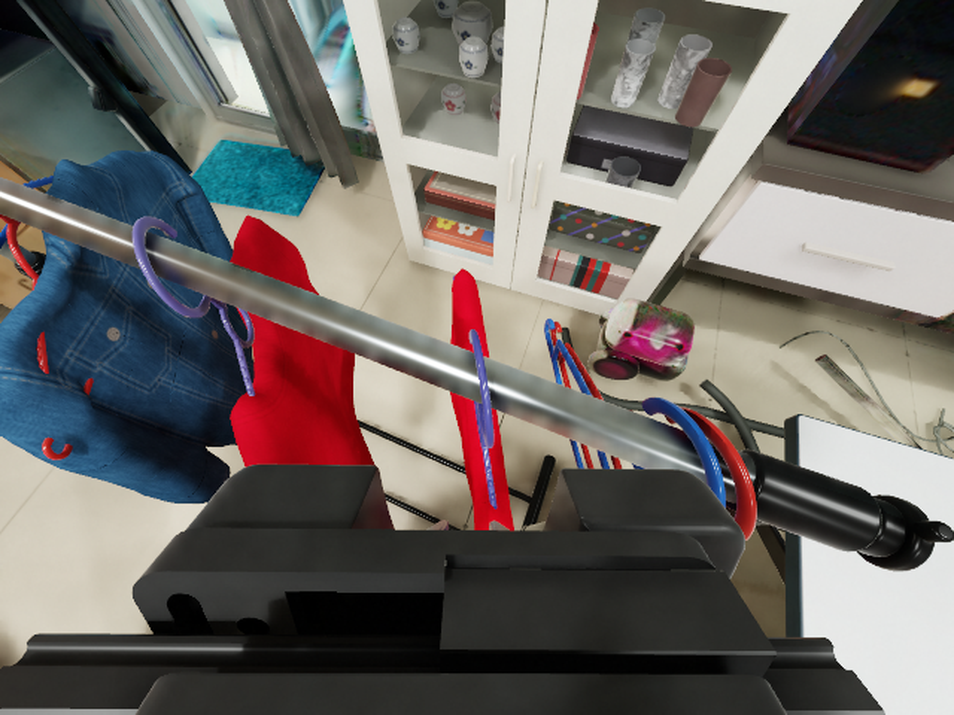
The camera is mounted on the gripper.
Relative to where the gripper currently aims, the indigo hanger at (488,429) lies 9 mm to the right and 23 mm up.
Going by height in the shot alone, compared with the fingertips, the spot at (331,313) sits higher.
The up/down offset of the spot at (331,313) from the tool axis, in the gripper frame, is 67 mm up.
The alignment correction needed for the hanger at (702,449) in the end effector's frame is 97 mm to the right and 28 mm up.
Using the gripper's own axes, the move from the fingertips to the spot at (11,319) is 372 mm to the left, 27 mm up and 181 mm forward.
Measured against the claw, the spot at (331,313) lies left.
